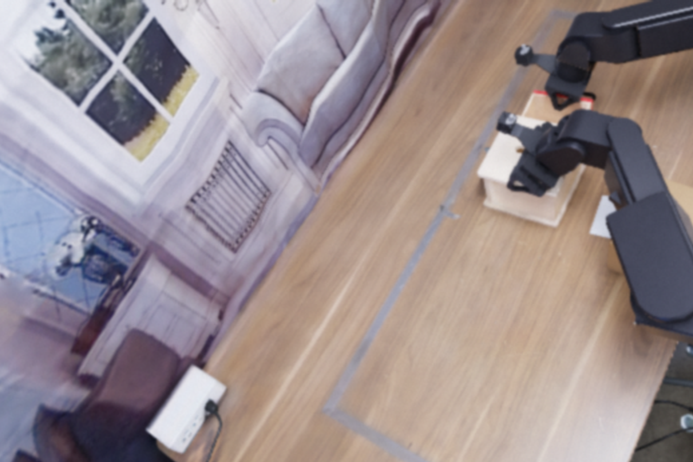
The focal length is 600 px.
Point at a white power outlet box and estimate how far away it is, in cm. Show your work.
Location: (179, 427)
Edges: (168, 397), (204, 421)
Size in pixels = √((204 - 168)² + (421 - 397)²) = 43 px
Real size ≈ 8.1 cm
Distance = focal length × real size / size in pixels = 600 × 8.1 / 43 = 113.0 cm
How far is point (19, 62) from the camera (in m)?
0.689
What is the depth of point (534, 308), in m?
1.056
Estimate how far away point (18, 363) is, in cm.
82.3
